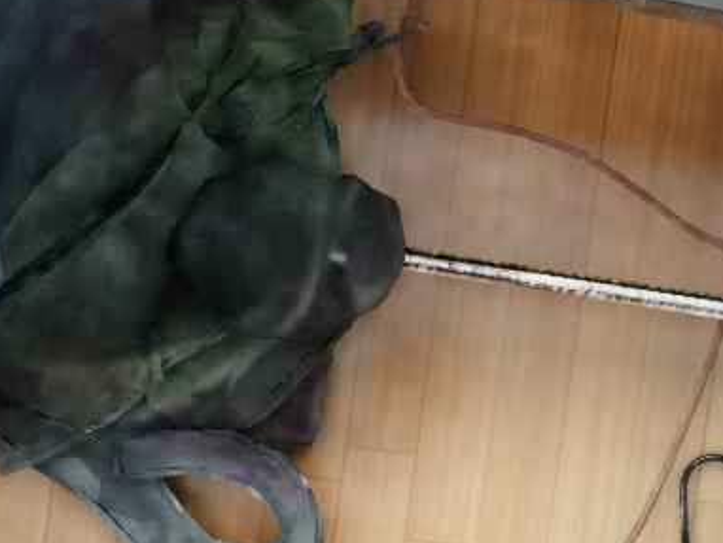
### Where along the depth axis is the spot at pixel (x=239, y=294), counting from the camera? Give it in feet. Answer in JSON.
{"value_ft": 4.1}

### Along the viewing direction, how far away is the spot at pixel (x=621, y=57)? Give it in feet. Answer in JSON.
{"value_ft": 4.5}

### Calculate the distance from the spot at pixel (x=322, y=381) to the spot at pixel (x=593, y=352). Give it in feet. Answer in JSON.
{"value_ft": 0.7}

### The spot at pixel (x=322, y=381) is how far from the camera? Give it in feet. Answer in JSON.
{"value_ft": 4.5}

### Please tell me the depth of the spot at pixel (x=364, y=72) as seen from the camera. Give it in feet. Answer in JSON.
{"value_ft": 4.5}

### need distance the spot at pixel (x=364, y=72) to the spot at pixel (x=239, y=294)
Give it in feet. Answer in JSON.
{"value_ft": 0.8}

